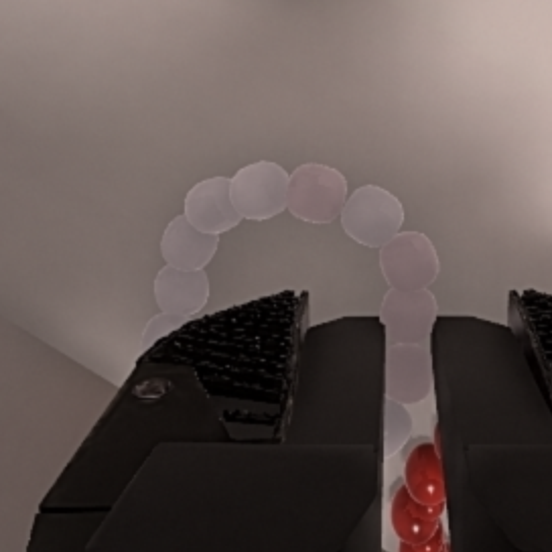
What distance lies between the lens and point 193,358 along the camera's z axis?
11.1 centimetres

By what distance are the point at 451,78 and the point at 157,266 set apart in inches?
3.32

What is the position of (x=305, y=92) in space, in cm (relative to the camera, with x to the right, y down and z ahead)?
(0.7, -4.2, 14.2)

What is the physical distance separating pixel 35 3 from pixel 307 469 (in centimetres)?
12.6

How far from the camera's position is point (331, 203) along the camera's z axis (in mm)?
128

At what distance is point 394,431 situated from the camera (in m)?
0.138

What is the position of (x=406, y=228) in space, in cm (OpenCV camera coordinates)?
(3.2, -1.2, 14.8)

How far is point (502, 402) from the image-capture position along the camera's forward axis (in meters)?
0.090

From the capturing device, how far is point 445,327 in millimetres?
131

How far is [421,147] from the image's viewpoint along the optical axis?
0.462ft

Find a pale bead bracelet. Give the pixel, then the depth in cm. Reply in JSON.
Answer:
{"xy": [177, 291], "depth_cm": 15.4}

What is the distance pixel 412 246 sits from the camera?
128 mm

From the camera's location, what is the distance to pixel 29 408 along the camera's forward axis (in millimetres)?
160
